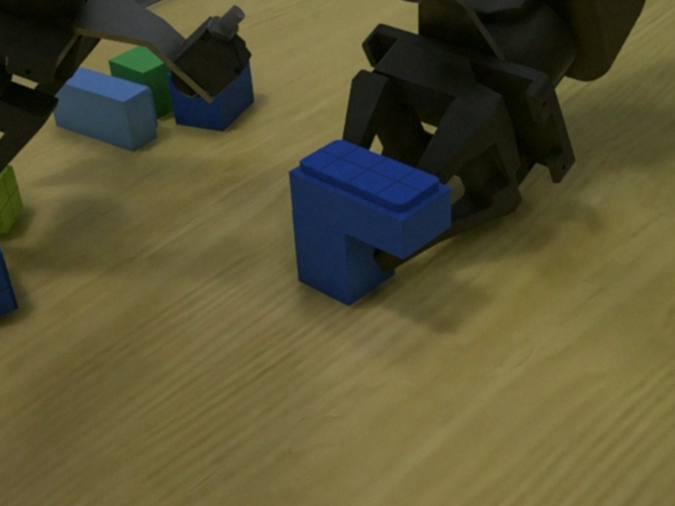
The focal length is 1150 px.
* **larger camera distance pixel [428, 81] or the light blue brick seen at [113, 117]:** light blue brick seen at [113, 117]
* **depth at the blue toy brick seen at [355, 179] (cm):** 48
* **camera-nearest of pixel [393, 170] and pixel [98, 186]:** pixel [393, 170]
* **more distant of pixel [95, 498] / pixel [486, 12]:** pixel [486, 12]
